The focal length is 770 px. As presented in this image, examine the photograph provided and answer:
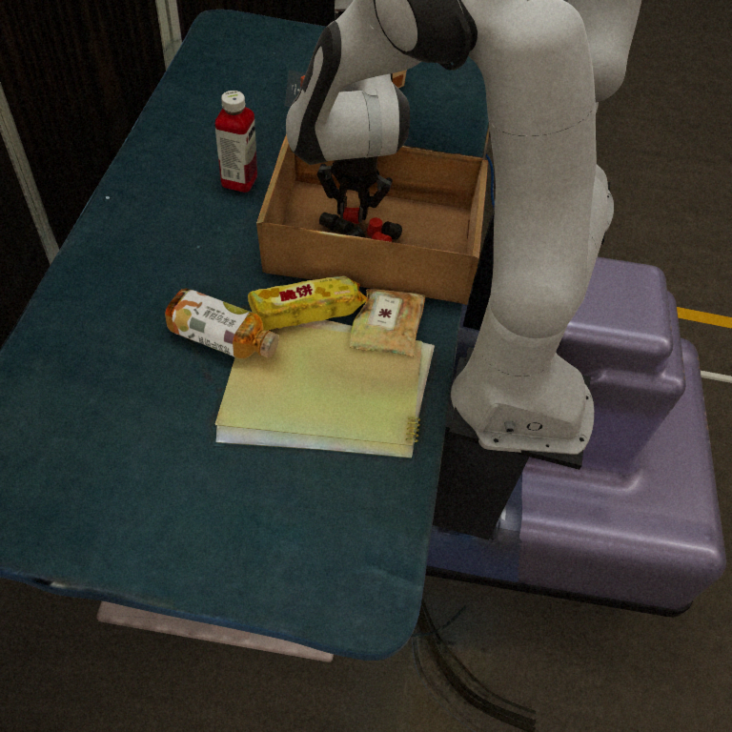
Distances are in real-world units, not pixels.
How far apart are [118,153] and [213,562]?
0.871 metres

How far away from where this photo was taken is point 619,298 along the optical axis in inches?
52.22

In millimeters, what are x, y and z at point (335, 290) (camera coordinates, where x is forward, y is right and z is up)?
(1264, -51, 125)

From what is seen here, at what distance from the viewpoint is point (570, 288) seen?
85.8 cm

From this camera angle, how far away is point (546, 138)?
774 millimetres

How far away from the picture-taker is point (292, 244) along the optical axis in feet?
4.202

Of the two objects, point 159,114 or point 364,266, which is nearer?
point 364,266

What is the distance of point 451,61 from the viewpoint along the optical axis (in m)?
0.768

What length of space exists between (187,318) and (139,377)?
11.8 cm

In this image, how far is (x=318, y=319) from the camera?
1.274 metres

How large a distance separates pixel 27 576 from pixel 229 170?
78.5 centimetres

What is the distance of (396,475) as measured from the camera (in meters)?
1.127

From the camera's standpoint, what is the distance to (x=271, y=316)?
123.0cm

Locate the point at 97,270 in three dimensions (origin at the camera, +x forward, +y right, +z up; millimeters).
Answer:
(1319, -461, 164)

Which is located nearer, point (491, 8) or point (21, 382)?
point (491, 8)

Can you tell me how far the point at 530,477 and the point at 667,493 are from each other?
0.915 ft

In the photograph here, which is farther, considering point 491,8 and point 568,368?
point 568,368
